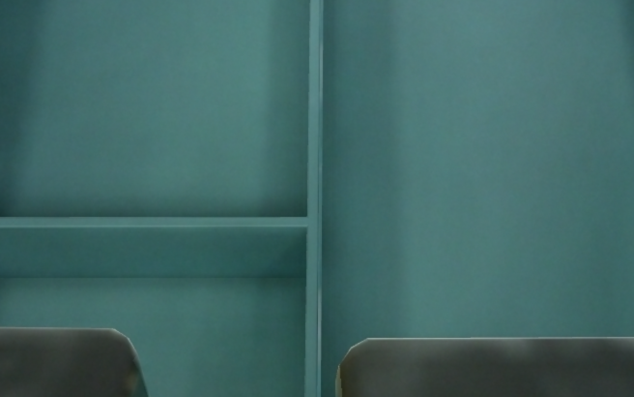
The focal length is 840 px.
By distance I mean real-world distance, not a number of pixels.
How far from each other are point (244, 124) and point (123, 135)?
0.024 meters

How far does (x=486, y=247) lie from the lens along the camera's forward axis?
6.10 inches

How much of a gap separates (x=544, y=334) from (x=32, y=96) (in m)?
0.109

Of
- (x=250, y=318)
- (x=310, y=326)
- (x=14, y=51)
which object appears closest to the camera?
(x=310, y=326)

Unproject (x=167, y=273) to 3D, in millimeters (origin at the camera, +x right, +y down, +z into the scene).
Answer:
(-27, 13, 152)

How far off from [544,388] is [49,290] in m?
0.141

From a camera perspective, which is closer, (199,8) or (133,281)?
(133,281)

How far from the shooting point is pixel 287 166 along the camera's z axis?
0.533ft

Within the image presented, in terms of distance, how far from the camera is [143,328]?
15.1 centimetres

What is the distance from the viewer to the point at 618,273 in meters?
0.153

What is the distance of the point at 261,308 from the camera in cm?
15.2

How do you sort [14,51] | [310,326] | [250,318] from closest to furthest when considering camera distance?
[310,326] < [250,318] < [14,51]

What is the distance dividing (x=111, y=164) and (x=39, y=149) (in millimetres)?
15

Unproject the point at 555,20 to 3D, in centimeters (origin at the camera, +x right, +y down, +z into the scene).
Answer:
(5.0, -3.7, 17.4)

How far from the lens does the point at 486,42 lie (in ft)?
0.565

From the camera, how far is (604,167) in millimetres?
161

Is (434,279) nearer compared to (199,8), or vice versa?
(434,279)

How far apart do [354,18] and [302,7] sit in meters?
0.011

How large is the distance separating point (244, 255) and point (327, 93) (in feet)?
0.140

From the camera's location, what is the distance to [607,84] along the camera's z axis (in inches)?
6.61

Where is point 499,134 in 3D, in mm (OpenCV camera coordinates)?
(36, -13, 164)

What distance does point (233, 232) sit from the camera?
13.2 cm

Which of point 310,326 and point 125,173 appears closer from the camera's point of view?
point 310,326
